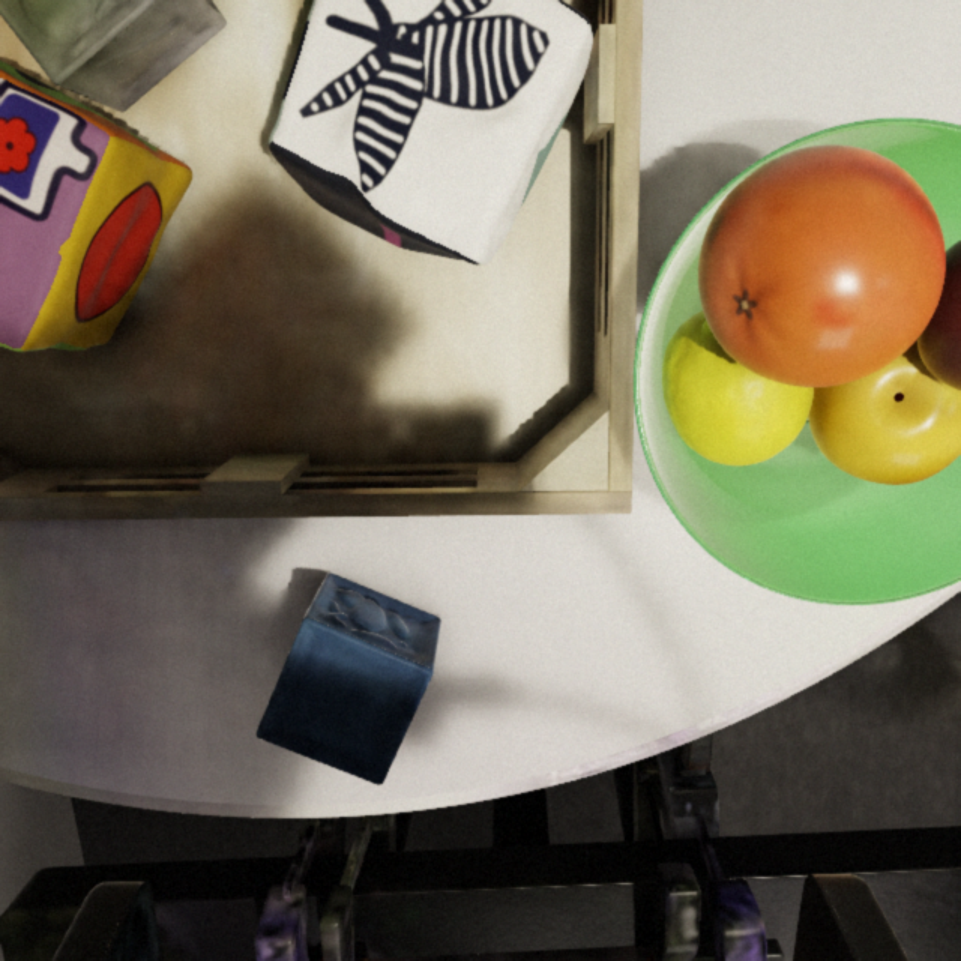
Ignoring sideways offset, the orange fruit seen at (859,263) is ahead of the fingertips along the approach axis by 14 cm.
From the end effector fingertips to the blue cube seen at (356,631) it is 22 cm.
For the fingertips to be even with the white cube seen at (416,111), the arm must advance 18 cm.
